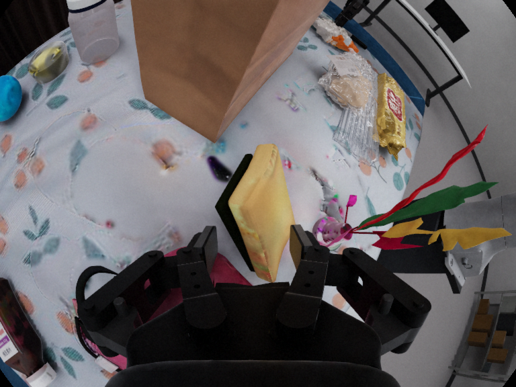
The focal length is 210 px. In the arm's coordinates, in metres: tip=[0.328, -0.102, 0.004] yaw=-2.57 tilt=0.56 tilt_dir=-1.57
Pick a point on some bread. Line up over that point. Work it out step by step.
Bread: pixel (358, 91)
Going straight down, the gripper lands at: (248, 240)
Error right in the image ≈ 0.162 m
Error up in the image ≈ 0.197 m
Image right, in the arm's axes = (cos(yaw), sin(yaw)) = (cos(-2.57), sin(-2.57)) = (-0.841, -0.541)
Image up, in the arm's axes = (-sin(yaw), cos(yaw)) = (0.541, -0.841)
Move = error right · image right + error up · image up = 0.162 · (-0.841, -0.541) + 0.197 · (0.541, -0.841) = (-0.030, -0.253) m
New position = tip + move = (0.328, -0.102) + (-0.030, -0.253) = (0.298, -0.355) m
Length of the move = √((-0.030)² + (-0.253)²) = 0.255 m
Lined up before moving (within 0.02 m)? 0.255 ≥ 0.02, so no
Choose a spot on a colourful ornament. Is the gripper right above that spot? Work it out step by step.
Colourful ornament: pixel (330, 236)
Going straight down, the gripper lands at: (248, 240)
Error right in the image ≈ 0.096 m
Error up in the image ≈ 0.001 m
Image right, in the arm's axes = (cos(yaw), sin(yaw)) = (cos(-2.57), sin(-2.57)) = (-0.841, -0.541)
Image up, in the arm's axes = (-sin(yaw), cos(yaw)) = (0.541, -0.841)
Move = error right · image right + error up · image up = 0.096 · (-0.841, -0.541) + 0.001 · (0.541, -0.841) = (-0.080, -0.053) m
New position = tip + move = (0.328, -0.102) + (-0.080, -0.053) = (0.248, -0.155) m
Length of the move = √((-0.080)² + (-0.053)²) = 0.096 m
Lined up (within 0.02 m)? 0.096 ≥ 0.02, so no
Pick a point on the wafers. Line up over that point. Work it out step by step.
Wafers: pixel (389, 111)
Going straight down, the gripper lands at: (248, 240)
Error right in the image ≈ 0.229 m
Error up in the image ≈ 0.183 m
Image right, in the arm's axes = (cos(yaw), sin(yaw)) = (cos(-2.57), sin(-2.57)) = (-0.841, -0.541)
Image up, in the arm's axes = (-sin(yaw), cos(yaw)) = (0.541, -0.841)
Move = error right · image right + error up · image up = 0.229 · (-0.841, -0.541) + 0.183 · (0.541, -0.841) = (-0.094, -0.278) m
New position = tip + move = (0.328, -0.102) + (-0.094, -0.278) = (0.234, -0.380) m
Length of the move = √((-0.094)² + (-0.278)²) = 0.293 m
Lined up before moving (within 0.02 m)? 0.293 ≥ 0.02, so no
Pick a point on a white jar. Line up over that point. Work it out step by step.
White jar: pixel (93, 48)
Going straight down, the gripper lands at: (248, 240)
Error right in the image ≈ -0.195 m
Error up in the image ≈ 0.209 m
Image right, in the arm's axes = (cos(yaw), sin(yaw)) = (cos(-2.57), sin(-2.57)) = (-0.841, -0.541)
Image up, in the arm's axes = (-sin(yaw), cos(yaw)) = (0.541, -0.841)
Move = error right · image right + error up · image up = -0.195 · (-0.841, -0.541) + 0.209 · (0.541, -0.841) = (0.277, -0.070) m
New position = tip + move = (0.328, -0.102) + (0.277, -0.070) = (0.605, -0.172) m
Length of the move = √(0.277² + (-0.070)²) = 0.286 m
Lined up before moving (within 0.02 m)? 0.286 ≥ 0.02, so no
